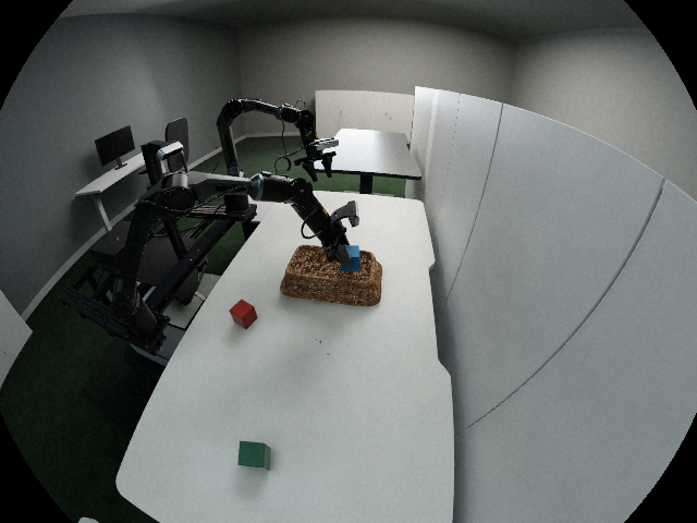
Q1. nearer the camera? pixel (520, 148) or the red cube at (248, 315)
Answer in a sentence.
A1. Comparing pixel (520, 148) with the red cube at (248, 315), the nearer to the camera is pixel (520, 148).

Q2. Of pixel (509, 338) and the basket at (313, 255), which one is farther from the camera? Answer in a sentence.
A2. Comparing how far the basket at (313, 255) and pixel (509, 338) are from the camera, the farther is the basket at (313, 255).

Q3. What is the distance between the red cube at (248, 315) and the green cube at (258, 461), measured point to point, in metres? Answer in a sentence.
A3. The estimated distance from the green cube at (258, 461) to the red cube at (248, 315) is 0.365 m.

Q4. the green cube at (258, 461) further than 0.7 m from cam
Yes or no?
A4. No.

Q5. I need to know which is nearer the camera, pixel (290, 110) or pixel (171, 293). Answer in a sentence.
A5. Measured from the camera, the closer of pixel (290, 110) and pixel (171, 293) is pixel (171, 293).

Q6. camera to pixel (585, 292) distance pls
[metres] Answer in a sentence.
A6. The camera sees pixel (585, 292) at a depth of 0.207 m.

